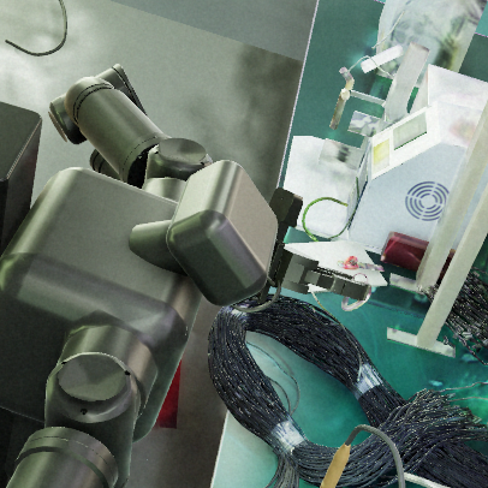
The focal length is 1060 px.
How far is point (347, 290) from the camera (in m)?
1.64
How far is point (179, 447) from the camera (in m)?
2.69
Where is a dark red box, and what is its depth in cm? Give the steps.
Position in the image: (400, 243)
Edge pixels: (383, 245), (423, 257)
Size in pixels = sqrt((423 - 383)**2 + (257 - 245)**2) = 42 px
Physical size ~ 8.5 cm
Distance = focal length * physical size / size in pixels = 1060 * 8.5 / 42 = 214.5 cm
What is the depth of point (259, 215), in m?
1.16
